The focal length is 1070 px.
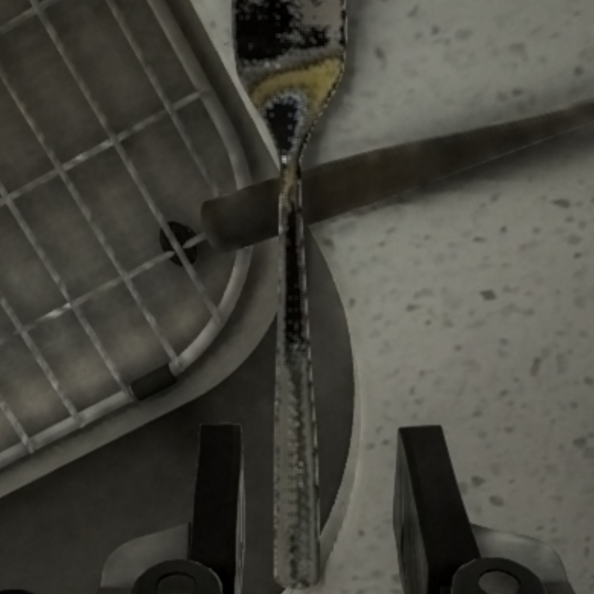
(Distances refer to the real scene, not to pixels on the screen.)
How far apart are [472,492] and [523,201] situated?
0.07m

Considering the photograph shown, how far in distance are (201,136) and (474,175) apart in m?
0.24

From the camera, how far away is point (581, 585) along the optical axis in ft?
0.91

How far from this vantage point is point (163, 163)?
1.563 feet

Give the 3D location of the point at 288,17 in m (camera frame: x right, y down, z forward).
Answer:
(-0.002, -0.060, 0.231)

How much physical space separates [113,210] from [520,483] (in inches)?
10.62

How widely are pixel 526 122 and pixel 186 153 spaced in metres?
0.26

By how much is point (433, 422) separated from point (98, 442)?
26.2 centimetres

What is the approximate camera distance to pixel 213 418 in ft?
1.53

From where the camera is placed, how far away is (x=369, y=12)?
23.5 centimetres

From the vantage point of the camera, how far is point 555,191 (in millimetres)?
248

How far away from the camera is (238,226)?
246mm

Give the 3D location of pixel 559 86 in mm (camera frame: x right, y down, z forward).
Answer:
(58, -47, 241)

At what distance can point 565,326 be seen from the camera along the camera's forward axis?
25.7 cm

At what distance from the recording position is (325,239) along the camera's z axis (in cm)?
24.9

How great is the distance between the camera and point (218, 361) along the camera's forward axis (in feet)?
1.59

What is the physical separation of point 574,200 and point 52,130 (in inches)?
11.28

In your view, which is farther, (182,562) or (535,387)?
(535,387)

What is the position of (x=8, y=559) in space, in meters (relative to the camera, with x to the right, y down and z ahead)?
(-0.121, 0.110, 0.440)
